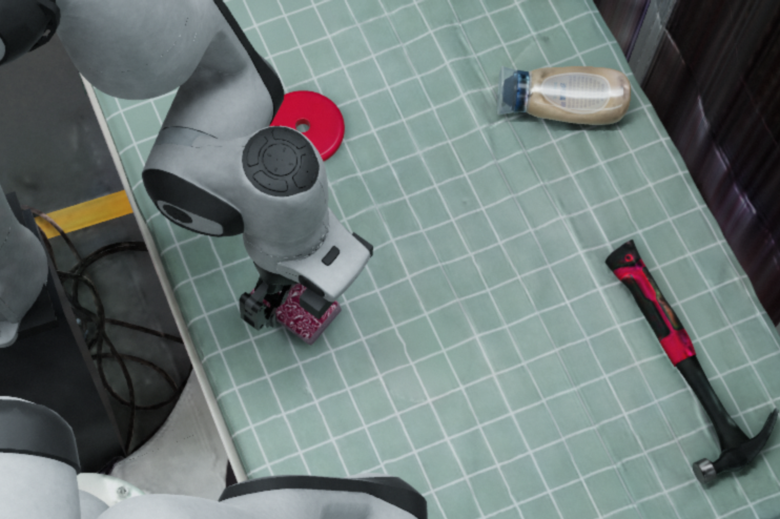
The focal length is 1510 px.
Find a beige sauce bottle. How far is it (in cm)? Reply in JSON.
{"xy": [578, 90], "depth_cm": 175.6}
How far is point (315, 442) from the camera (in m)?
1.665
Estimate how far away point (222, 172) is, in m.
1.395
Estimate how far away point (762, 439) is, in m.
1.627
